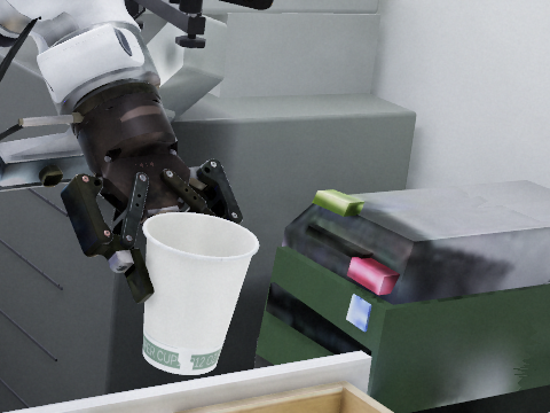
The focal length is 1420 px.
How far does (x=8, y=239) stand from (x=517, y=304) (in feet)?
3.46

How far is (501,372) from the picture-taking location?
2.23m

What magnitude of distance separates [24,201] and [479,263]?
0.95m

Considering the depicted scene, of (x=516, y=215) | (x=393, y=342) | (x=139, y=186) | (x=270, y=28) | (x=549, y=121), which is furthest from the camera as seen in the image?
(x=270, y=28)

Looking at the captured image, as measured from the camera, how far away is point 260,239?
254.5cm

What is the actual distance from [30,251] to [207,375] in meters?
0.42

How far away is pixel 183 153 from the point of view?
2396 mm

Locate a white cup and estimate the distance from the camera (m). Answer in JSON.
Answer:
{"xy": [190, 329], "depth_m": 1.072}

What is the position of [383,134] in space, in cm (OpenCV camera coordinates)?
(20.1, -13.3, 263.3)

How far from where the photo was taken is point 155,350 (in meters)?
1.09

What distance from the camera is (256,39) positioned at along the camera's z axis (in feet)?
8.50

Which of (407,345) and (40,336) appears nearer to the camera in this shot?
(407,345)

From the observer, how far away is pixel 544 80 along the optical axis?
95.78 inches

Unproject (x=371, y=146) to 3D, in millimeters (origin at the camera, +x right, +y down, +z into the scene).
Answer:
(179, -111, 2626)

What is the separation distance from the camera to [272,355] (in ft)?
7.50

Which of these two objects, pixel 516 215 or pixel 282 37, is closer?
pixel 516 215

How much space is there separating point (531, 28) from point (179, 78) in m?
0.67

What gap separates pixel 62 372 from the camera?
8.516ft
